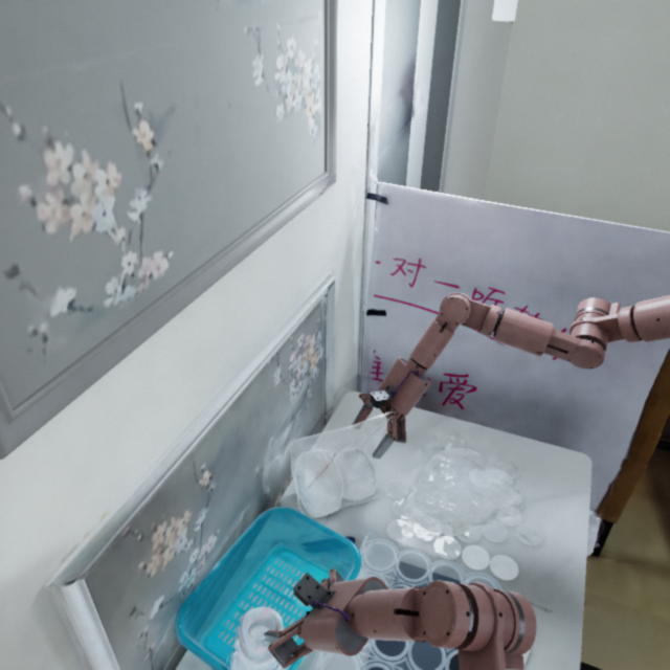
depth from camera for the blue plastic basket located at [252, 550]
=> 105 cm
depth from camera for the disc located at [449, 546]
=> 111 cm
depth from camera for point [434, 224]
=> 128 cm
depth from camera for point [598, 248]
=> 118 cm
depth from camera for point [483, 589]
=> 54 cm
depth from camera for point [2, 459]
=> 52 cm
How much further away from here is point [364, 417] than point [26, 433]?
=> 66 cm
